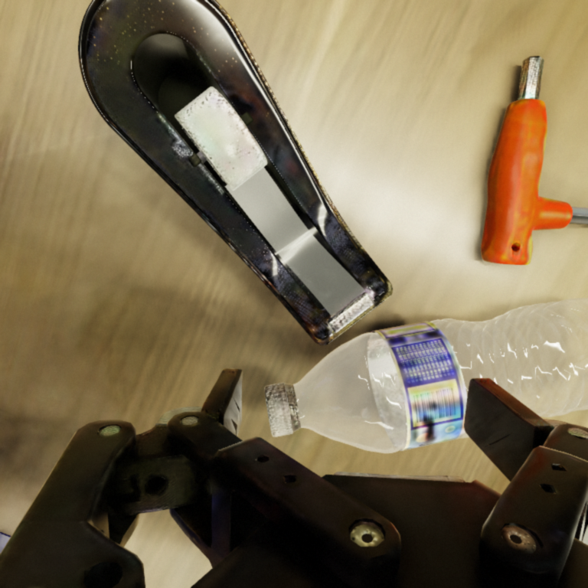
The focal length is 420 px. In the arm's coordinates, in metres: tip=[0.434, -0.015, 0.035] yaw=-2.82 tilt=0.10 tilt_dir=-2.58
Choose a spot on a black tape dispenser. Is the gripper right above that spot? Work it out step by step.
Black tape dispenser: at (254, 175)
Spot straight below the gripper: (314, 323)
Offset right in the image ~ -0.039 m
Offset up in the image ~ 0.083 m
Image right, in the arm's axes = (cos(yaw), sin(yaw)) = (cos(-2.82), sin(-2.82)) = (-0.949, -0.316)
Image up, in the arm's axes = (-sin(yaw), cos(yaw)) = (0.316, -0.949)
Move = offset right * image right + offset up * image up = -0.039 * (-0.949, -0.316) + 0.083 * (0.316, -0.949) = (0.063, -0.066) m
New position = tip + move = (0.434, -0.015) + (0.063, -0.066) = (0.497, -0.081) m
Length of the move = sqrt(0.063**2 + (-0.066)**2) = 0.091 m
Lined up (within 0.02 m)? 0.091 >= 0.02, so no
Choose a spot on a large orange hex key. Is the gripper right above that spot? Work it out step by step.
Large orange hex key: at (514, 240)
Spot straight below the gripper: (314, 323)
Offset right in the image ~ 0.108 m
Offset up in the image ~ 0.056 m
Image right, in the arm's axes = (cos(yaw), sin(yaw)) = (cos(-2.82), sin(-2.82)) = (-0.949, -0.316)
Image up, in the arm's axes = (-sin(yaw), cos(yaw)) = (0.316, -0.949)
Move = offset right * image right + offset up * image up = 0.108 * (-0.949, -0.316) + 0.056 * (0.316, -0.949) = (-0.085, -0.087) m
New position = tip + move = (0.434, -0.015) + (-0.085, -0.087) = (0.349, -0.102) m
Length of the move = sqrt((-0.085)**2 + (-0.087)**2) = 0.122 m
Lined up (within 0.02 m)? 0.122 >= 0.02, so no
